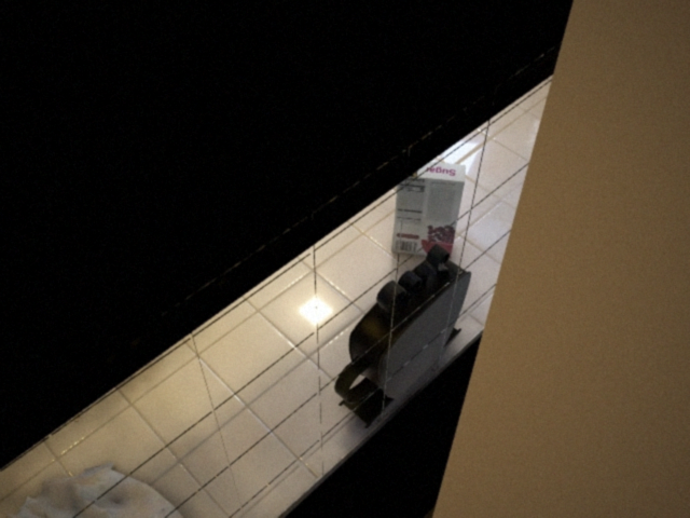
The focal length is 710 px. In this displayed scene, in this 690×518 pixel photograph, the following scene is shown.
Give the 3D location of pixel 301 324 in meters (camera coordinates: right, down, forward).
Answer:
(-0.065, 0.096, 1.053)

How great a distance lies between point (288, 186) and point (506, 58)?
0.246 meters

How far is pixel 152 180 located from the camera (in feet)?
1.285

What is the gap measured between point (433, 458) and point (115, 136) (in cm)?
119.1

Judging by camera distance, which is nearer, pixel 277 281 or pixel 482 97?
pixel 482 97

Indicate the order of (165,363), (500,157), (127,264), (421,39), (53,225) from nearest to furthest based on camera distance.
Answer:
(53,225) → (127,264) → (421,39) → (165,363) → (500,157)

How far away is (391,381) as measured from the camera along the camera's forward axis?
0.887m

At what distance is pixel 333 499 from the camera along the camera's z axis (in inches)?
42.81

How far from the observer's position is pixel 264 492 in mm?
891

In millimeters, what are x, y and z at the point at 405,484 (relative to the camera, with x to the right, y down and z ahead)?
(117, 433, 1372)

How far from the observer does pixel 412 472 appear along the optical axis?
135.4 cm

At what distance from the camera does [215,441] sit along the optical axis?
93.4 centimetres

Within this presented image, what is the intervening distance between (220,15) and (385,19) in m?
0.136

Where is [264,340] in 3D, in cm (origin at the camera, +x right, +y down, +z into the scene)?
(-11.7, 11.8, 103.4)

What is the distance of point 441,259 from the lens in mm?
829

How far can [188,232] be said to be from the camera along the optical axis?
1.438ft

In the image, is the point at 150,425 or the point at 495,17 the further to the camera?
the point at 150,425

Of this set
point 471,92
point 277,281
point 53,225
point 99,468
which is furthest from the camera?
point 277,281

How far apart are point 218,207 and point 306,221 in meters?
0.098

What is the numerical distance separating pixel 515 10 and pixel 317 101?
0.712ft

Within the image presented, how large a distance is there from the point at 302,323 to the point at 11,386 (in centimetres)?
66.2

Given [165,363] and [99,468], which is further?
[165,363]

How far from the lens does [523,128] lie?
133.5 cm
